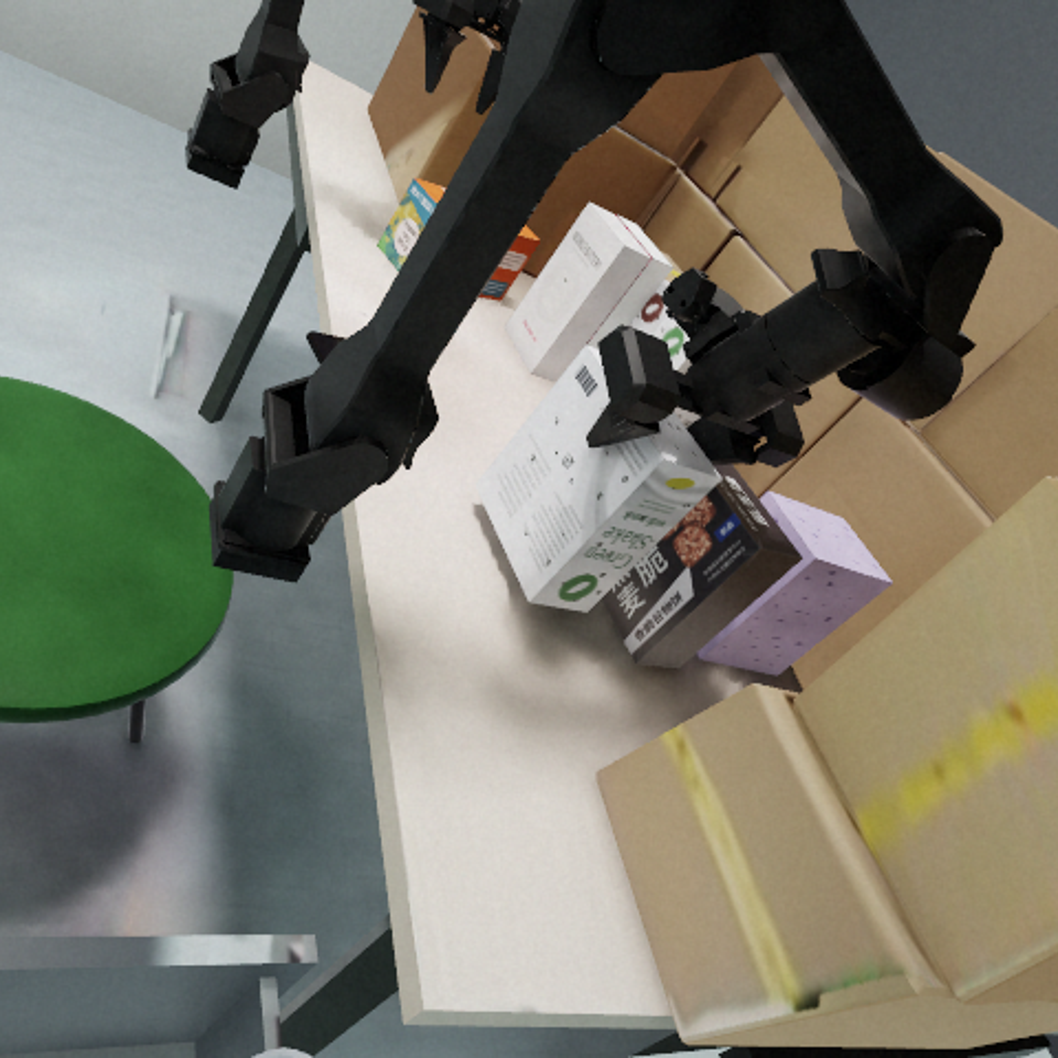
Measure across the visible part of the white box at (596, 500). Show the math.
Physical size ≈ 15.1 cm
Edge pixels: (521, 425), (647, 552)
Size in the image = √((647 - 521)² + (552 - 425)²) = 179 px
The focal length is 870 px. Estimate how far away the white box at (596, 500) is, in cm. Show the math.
Depth = focal length · physical size / size in the image = 870 · 15.1 / 179 = 73.4 cm
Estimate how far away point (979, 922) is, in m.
0.412
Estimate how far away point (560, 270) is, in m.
1.064
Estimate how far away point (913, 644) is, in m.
0.474
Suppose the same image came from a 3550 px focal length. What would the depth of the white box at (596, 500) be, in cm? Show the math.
Depth = focal length · physical size / size in the image = 3550 · 15.1 / 179 = 299.5 cm
